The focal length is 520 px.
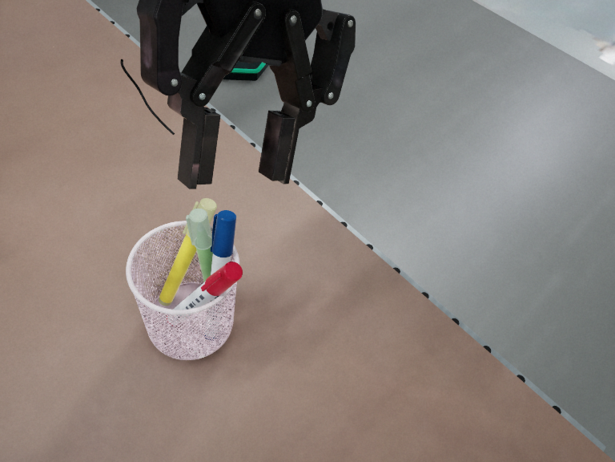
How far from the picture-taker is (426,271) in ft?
4.749

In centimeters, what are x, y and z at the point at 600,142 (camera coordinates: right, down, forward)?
(106.0, -32.0, 188.4)

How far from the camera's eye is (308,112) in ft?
1.191

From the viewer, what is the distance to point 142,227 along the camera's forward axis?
1.804 feet

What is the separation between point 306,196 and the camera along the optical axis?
1.980ft

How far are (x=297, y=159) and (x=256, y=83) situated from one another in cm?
38.6

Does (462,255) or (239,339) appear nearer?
(239,339)

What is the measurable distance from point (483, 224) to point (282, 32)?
1.374 metres

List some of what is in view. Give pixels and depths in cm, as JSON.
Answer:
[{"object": "yellow highlighter", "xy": [168, 289], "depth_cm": 47.7}, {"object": "pink pen holder", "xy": [204, 349], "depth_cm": 47.5}]

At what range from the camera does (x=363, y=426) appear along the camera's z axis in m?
0.453

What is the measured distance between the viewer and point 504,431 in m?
0.465

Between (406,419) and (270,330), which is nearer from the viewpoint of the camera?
(406,419)

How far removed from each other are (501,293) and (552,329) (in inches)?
6.07

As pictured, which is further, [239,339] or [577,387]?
[577,387]

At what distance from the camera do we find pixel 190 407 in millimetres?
445

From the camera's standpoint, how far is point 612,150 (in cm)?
186.5

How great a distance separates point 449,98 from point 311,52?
550mm

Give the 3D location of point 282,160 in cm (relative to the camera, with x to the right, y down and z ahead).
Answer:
(-1.8, -4.9, 36.7)
